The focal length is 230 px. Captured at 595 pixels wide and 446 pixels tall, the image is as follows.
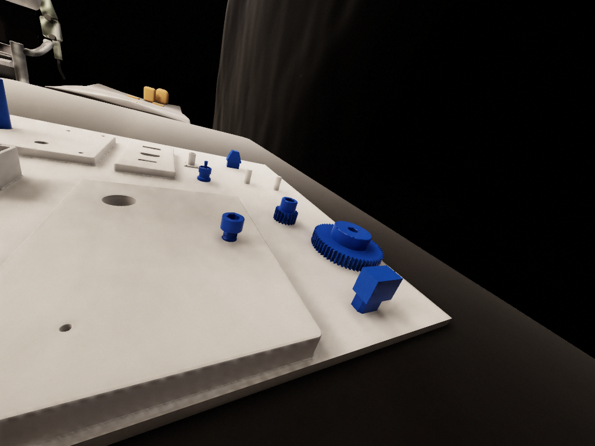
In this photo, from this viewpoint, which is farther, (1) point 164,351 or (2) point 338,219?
(2) point 338,219

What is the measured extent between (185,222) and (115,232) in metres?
0.035

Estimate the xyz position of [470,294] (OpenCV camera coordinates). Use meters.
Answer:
(0.157, 0.065, 0.206)

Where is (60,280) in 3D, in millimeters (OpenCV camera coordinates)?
(-84, 20, 80)

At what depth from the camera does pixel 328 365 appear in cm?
10.0

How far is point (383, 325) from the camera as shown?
12.7cm

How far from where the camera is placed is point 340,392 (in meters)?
0.093

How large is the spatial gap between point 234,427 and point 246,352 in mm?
23

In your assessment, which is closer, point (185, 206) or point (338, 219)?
point (185, 206)

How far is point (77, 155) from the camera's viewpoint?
7.90 inches

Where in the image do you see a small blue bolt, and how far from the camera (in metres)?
[233,221], 0.127 metres

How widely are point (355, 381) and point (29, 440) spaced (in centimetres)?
10.1

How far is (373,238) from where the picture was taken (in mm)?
266

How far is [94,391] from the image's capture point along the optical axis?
5.6cm

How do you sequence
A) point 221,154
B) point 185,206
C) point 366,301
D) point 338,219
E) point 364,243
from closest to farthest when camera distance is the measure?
point 366,301 < point 185,206 < point 364,243 < point 338,219 < point 221,154

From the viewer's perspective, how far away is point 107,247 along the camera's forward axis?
0.101 m

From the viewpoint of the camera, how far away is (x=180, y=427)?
69 millimetres
